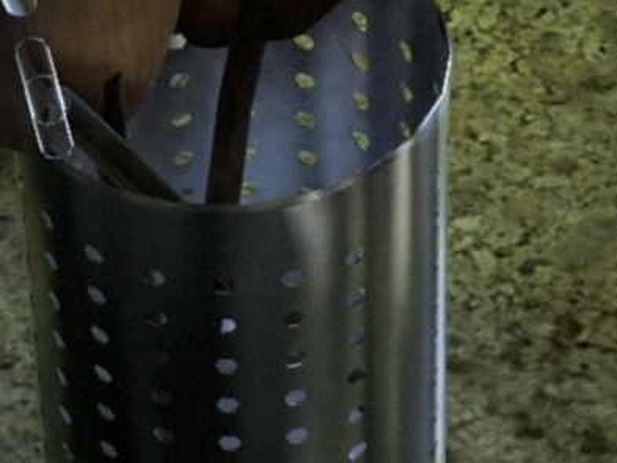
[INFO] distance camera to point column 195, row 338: 1012 mm
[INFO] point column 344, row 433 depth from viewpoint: 1049 mm
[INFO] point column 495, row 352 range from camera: 1190 mm
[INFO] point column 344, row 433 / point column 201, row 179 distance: 117 mm
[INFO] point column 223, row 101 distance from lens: 1065 mm
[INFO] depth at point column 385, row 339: 1036 mm
